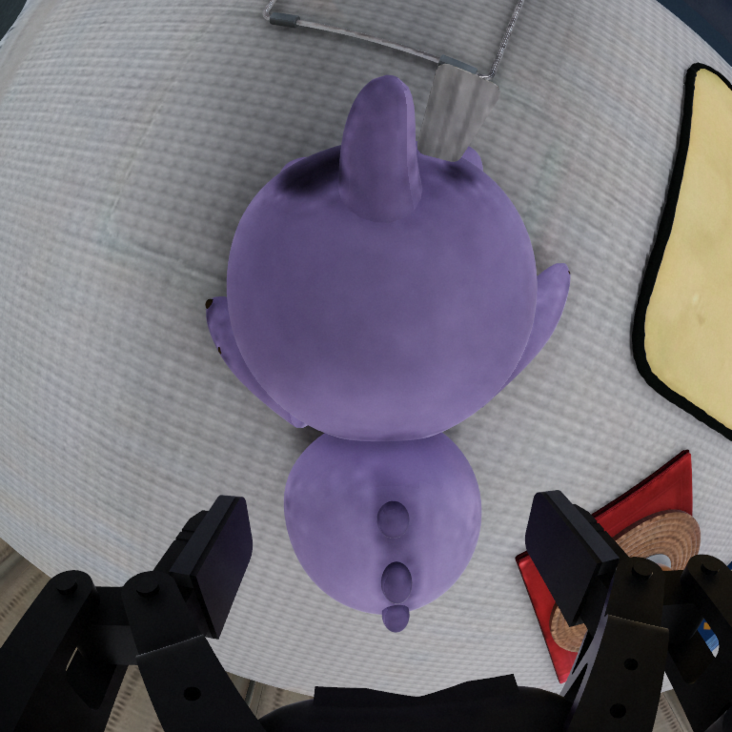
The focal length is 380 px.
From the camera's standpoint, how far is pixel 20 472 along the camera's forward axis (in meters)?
0.21

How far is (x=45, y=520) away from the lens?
223 millimetres

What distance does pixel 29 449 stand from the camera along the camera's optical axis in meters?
0.21

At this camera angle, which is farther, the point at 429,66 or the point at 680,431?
the point at 680,431

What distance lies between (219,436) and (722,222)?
374 mm

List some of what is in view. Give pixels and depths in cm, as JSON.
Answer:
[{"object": "purple plush toy", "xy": [358, 251], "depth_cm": 10.2}, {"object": "red booklet", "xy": [618, 512], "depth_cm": 20.7}, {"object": "metal rack", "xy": [274, 18], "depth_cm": 15.1}]

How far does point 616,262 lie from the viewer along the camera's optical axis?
185 mm

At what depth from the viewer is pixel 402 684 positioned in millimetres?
251

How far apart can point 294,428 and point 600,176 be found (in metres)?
0.23

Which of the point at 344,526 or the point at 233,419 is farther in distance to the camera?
the point at 233,419

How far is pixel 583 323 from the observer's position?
19.2 cm

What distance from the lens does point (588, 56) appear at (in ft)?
0.52

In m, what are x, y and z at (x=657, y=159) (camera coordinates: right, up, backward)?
(0.193, 0.137, -0.170)

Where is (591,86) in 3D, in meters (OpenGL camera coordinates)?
(0.143, 0.178, -0.163)

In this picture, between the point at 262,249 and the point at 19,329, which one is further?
the point at 19,329

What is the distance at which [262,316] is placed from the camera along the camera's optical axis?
11.5 cm

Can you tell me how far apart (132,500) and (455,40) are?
1.185ft

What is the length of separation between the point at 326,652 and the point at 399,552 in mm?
213
